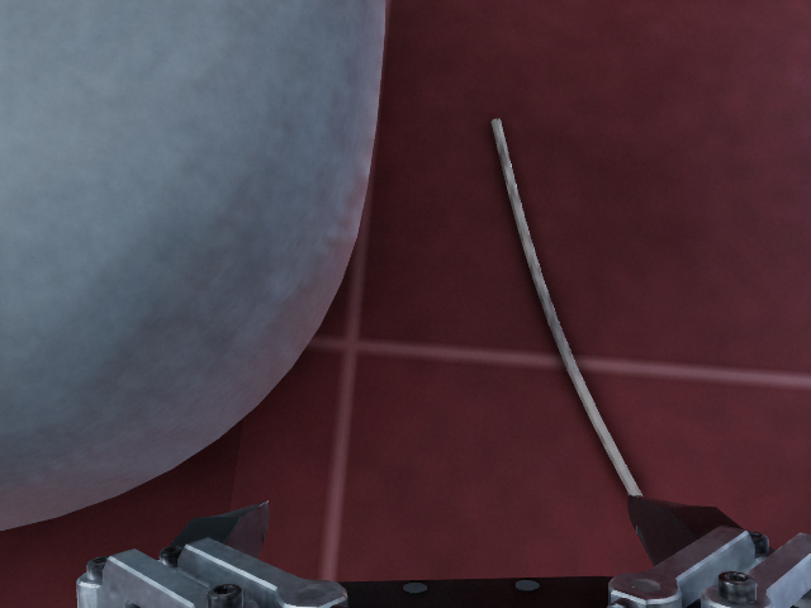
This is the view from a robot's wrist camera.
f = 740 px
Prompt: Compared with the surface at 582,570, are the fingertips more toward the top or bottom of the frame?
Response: top

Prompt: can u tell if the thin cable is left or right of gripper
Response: right

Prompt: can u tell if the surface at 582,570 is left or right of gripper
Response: right

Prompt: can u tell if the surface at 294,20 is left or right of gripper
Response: left

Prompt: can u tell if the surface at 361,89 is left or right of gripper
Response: left

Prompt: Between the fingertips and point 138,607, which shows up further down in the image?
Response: point 138,607

